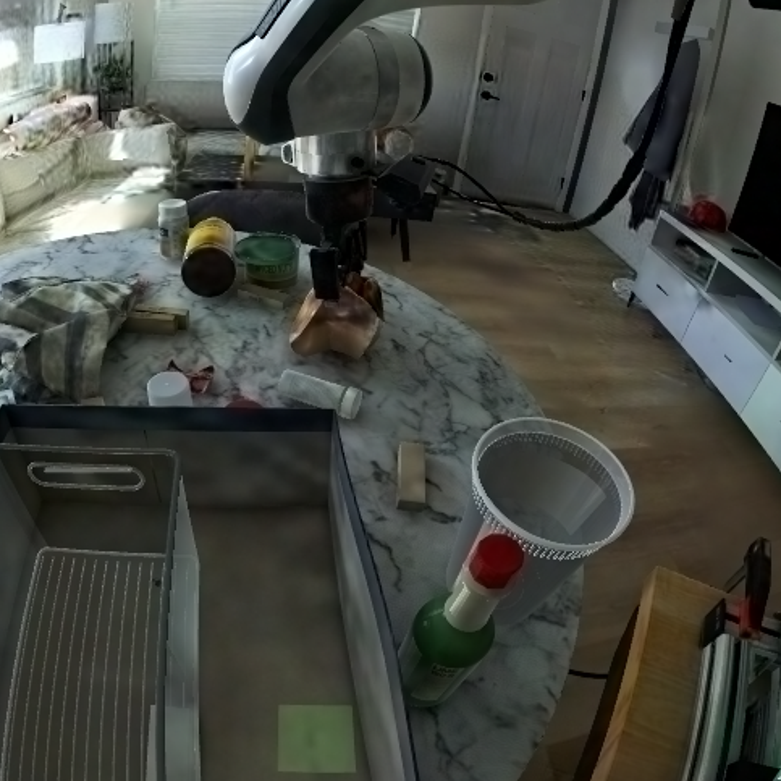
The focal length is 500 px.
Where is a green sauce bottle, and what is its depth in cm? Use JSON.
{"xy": [434, 663], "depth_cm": 23.9}
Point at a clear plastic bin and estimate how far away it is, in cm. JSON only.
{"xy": [7, 615], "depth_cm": 26.0}
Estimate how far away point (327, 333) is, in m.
0.59
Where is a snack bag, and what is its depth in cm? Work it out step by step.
Location: (361, 325)
Edge pixels: (299, 313), (383, 316)
Span in the image = √((383 − 299)² + (316 − 313)²) = 84 px
Actual span ≈ 10.1 cm
Distance from the camera = focal length × actual span / span in the image = 500 × 10.1 / 84 = 60.1 cm
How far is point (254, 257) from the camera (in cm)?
67.1
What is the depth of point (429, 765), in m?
0.25
